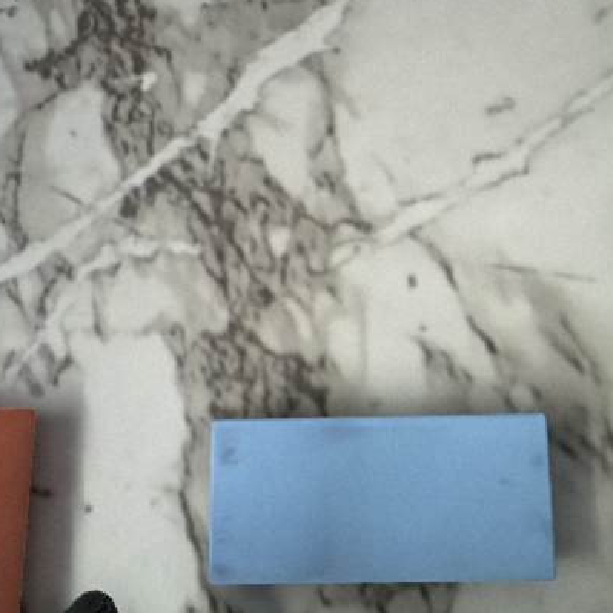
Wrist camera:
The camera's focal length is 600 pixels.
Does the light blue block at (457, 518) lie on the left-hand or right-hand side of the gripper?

right

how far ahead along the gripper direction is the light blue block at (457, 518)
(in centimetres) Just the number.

1.2

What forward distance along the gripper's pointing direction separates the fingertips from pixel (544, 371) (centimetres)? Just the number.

4.0

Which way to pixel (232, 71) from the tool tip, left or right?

left

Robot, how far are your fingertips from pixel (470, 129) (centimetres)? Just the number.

9.7

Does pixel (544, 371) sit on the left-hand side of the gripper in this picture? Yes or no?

no

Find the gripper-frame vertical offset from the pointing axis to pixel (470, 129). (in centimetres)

up 6.2

